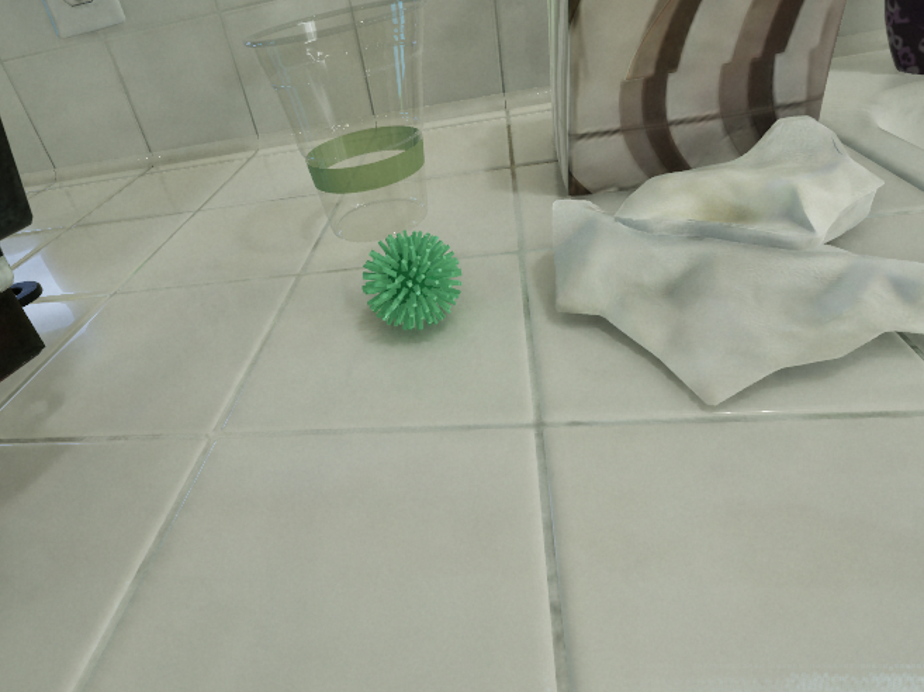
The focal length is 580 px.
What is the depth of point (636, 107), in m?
0.28
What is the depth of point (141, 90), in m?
0.53
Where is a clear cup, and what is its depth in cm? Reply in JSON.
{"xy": [376, 76], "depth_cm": 26.1}
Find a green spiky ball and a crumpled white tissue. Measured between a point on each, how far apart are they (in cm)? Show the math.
Green spiky ball: at (415, 289), depth: about 21.3 cm
Crumpled white tissue: at (637, 286), depth: about 20.6 cm
Difference in the image plane: about 7.9 cm
Depth difference = 21.3 - 20.6 = 0.7 cm
Straight-line distance = sqrt(difference in the image plane^2 + depth difference^2) = sqrt(7.9^2 + 0.7^2) = 7.9 cm
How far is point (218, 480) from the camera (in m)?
0.18
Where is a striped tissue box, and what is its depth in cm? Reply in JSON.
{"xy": [703, 56], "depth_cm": 26.0}
